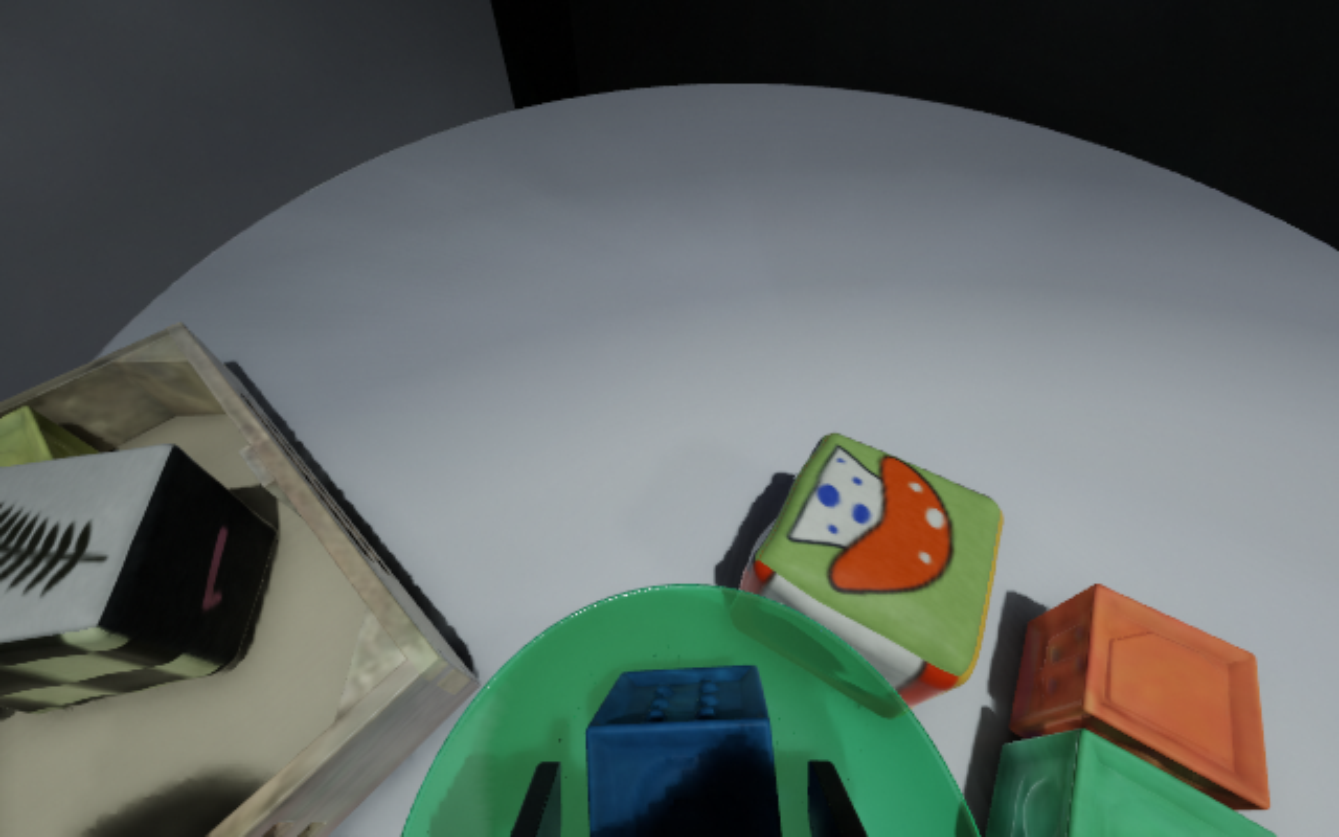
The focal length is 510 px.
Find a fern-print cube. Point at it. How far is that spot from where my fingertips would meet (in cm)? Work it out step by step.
Where the fingertips would meet: at (686, 774), depth: about 15.7 cm
Fern-print cube: at (120, 547), depth: about 18.4 cm
Forward = object depth - fingertip depth = 18.4 - 15.7 = 2.7 cm
Right of the fingertips: about -20.5 cm
Down from the fingertips: about -6.3 cm
Distance = sqrt(forward^2 + right^2 + down^2) = sqrt(2.7^2 + (-20.5)^2 + (-6.3)^2) = 21.6 cm
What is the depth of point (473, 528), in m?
0.28
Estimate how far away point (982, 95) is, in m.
0.72
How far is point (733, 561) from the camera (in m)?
0.27
